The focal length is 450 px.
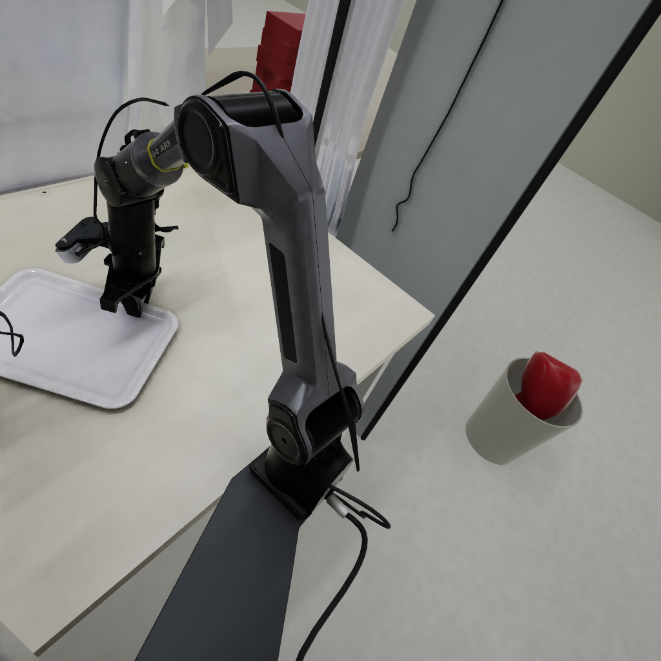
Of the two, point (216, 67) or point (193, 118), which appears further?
point (216, 67)

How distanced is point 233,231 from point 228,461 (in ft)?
1.648

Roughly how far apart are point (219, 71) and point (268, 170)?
1340mm

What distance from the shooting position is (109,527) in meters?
0.510

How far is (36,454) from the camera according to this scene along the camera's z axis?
53.9 centimetres

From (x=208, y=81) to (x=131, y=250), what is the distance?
1.012 metres

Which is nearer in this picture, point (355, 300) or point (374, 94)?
point (355, 300)

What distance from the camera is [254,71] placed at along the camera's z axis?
1.521 m

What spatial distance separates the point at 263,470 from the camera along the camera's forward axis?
549 millimetres

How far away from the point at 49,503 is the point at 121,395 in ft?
0.506

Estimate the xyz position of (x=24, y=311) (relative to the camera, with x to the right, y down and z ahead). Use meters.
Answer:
(-0.449, -0.028, 0.660)

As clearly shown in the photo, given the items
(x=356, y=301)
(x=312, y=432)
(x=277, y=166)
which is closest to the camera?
(x=277, y=166)

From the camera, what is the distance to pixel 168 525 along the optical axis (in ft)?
1.733

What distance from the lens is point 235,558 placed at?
494 mm

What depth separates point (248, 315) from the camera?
782 mm

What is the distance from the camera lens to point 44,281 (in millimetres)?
703

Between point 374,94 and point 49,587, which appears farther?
point 374,94

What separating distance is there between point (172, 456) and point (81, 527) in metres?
0.123

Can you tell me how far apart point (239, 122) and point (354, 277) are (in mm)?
607

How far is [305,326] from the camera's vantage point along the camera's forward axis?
0.403 metres

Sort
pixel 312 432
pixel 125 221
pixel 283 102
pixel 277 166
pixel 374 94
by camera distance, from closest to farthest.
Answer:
1. pixel 277 166
2. pixel 283 102
3. pixel 312 432
4. pixel 125 221
5. pixel 374 94

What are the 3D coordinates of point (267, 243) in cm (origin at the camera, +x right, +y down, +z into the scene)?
(-5.4, -7.5, 38.7)

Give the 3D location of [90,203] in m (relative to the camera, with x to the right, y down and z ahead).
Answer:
(-0.459, -0.244, 0.859)
